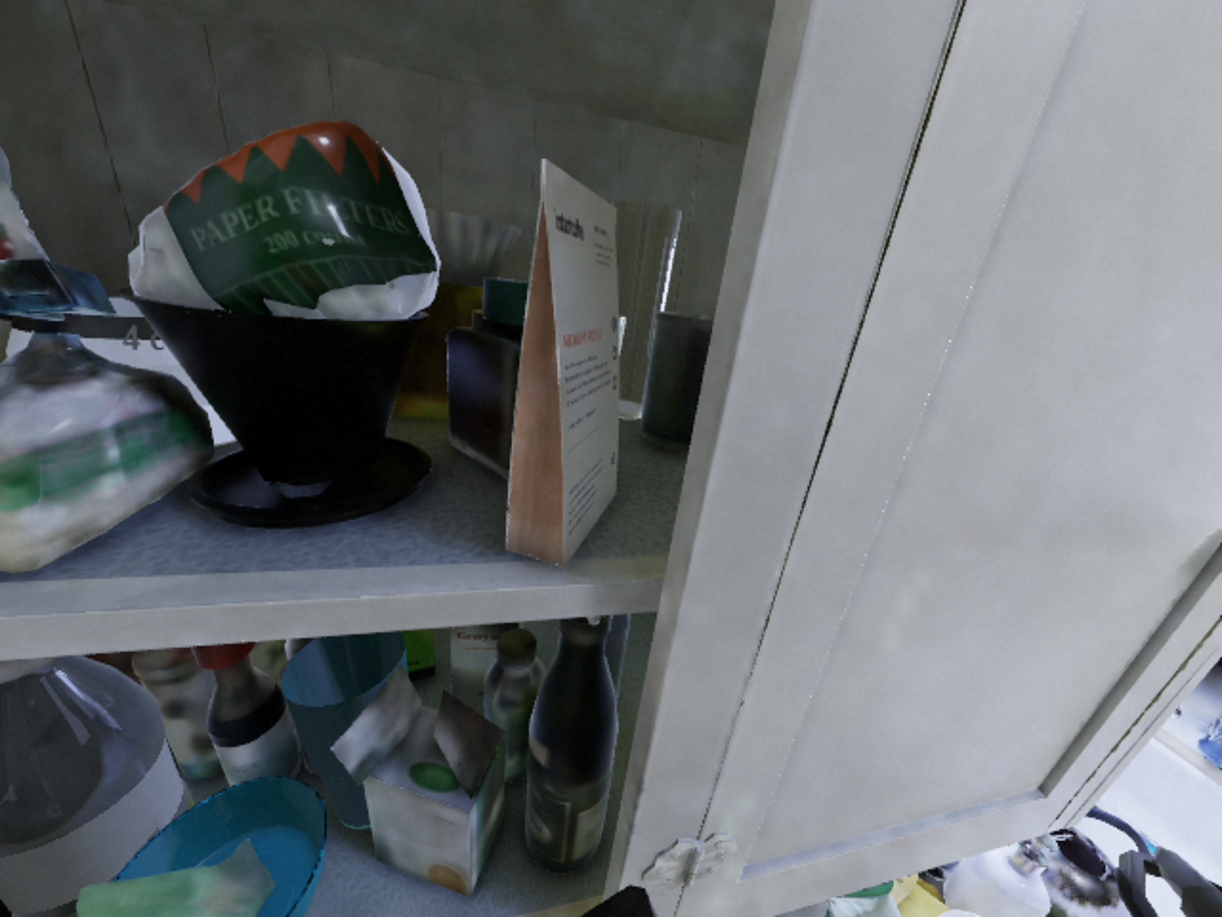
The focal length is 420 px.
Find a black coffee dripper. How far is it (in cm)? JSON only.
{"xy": [310, 394], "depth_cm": 19.6}
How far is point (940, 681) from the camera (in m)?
0.27
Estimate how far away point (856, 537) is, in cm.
18.8
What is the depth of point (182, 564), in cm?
17.1
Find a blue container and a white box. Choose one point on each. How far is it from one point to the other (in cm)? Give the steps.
Blue container: pixel (195, 837), depth ≈ 30.6 cm
White box: pixel (419, 780), depth ≈ 28.4 cm
Gap across the image ≈ 18.0 cm
Depth gap = 30.6 - 28.4 = 2.2 cm
Distance = sqrt(gap across the image^2 + depth gap^2) = sqrt(18.0^2 + 2.2^2) = 18.1 cm
